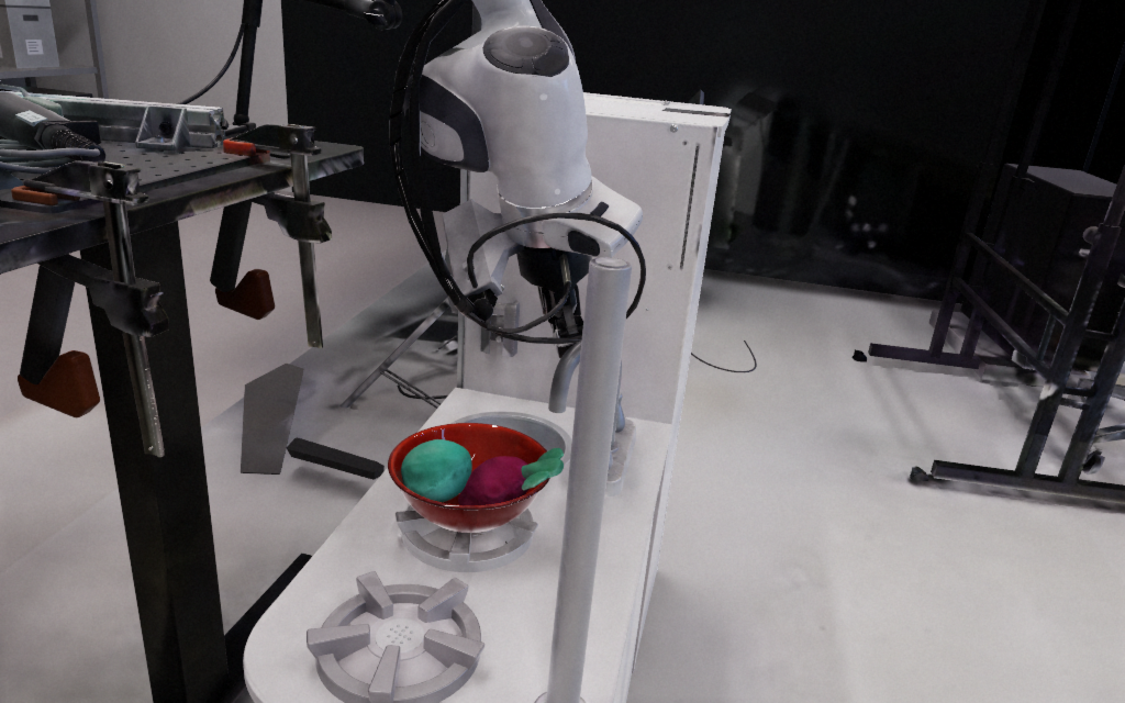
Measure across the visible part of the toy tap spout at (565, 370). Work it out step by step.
Physical size ≈ 7.6 cm
Edges: (553, 412), (573, 344)
Size in pixels = √((573 - 553)² + (412 - 344)²) = 71 px
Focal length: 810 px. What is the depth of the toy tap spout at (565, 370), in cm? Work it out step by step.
Depth = focal length × physical size / size in pixels = 810 × 7.6 / 71 = 86.7 cm
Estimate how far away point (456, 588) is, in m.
0.690
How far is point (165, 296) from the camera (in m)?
0.821
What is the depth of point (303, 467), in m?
1.683
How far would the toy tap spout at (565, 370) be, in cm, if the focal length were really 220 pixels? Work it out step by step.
Depth = focal length × physical size / size in pixels = 220 × 7.6 / 71 = 23.5 cm
